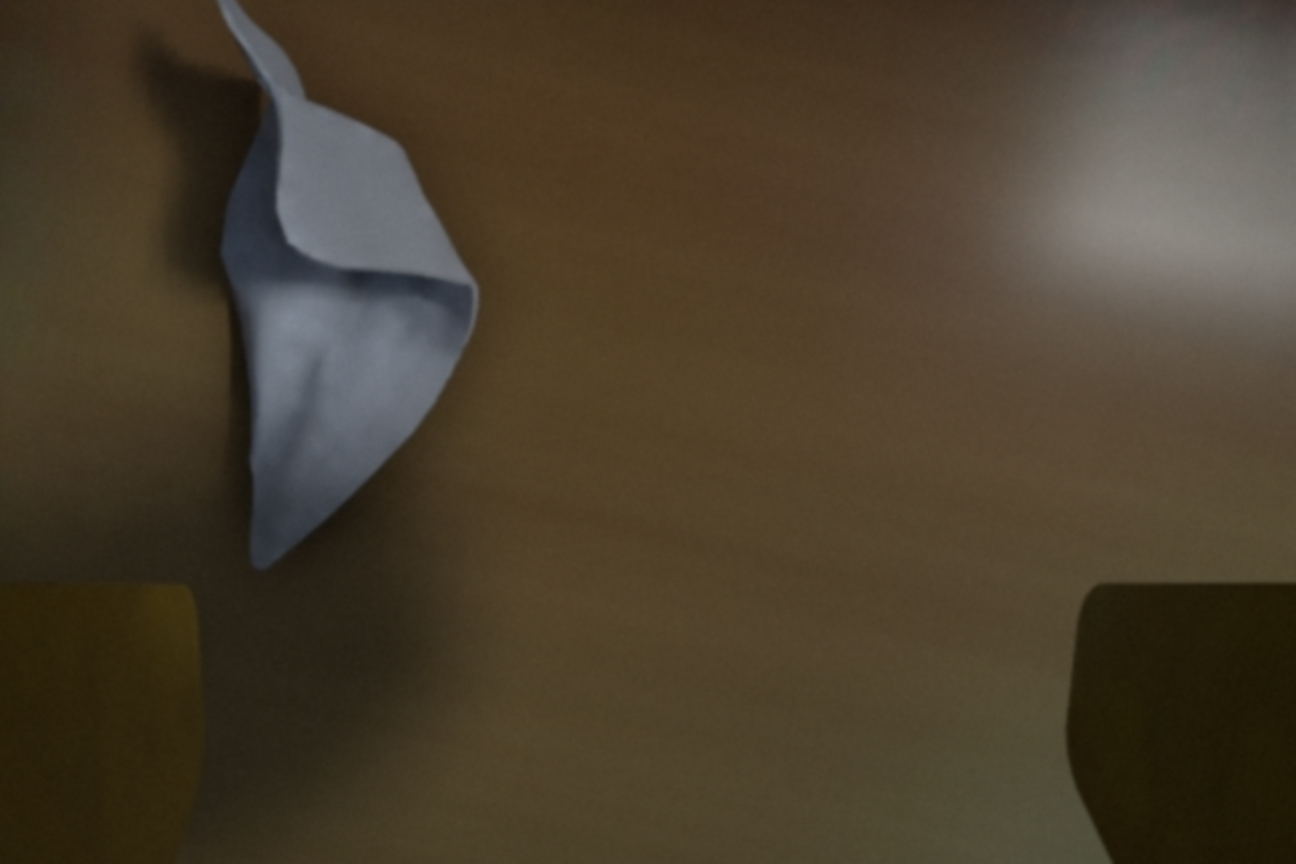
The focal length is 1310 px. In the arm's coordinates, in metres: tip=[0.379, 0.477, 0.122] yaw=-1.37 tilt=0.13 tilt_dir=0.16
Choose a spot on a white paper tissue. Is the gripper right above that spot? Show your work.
White paper tissue: pixel (358, 246)
Going straight down, the gripper lands at: (574, 456)
Error right in the picture ≈ -0.027 m
Error up in the picture ≈ 0.032 m
Picture right, in the arm's axes = (cos(yaw), sin(yaw)) = (cos(-1.37), sin(-1.37)) = (0.199, -0.980)
Picture up, in the arm's axes = (-sin(yaw), cos(yaw)) = (0.980, 0.199)
Move = error right × picture right + error up × picture up = -0.027 × (0.199, -0.980) + 0.032 × (0.980, 0.199) = (0.026, 0.033) m
Target = tip + move = (0.379, 0.477) + (0.026, 0.033) = (0.405, 0.510) m
Length of the move = √(0.026² + 0.033²) = 0.042 m
Lined up (within 0.02 m)? 0.042 ≥ 0.02, so no
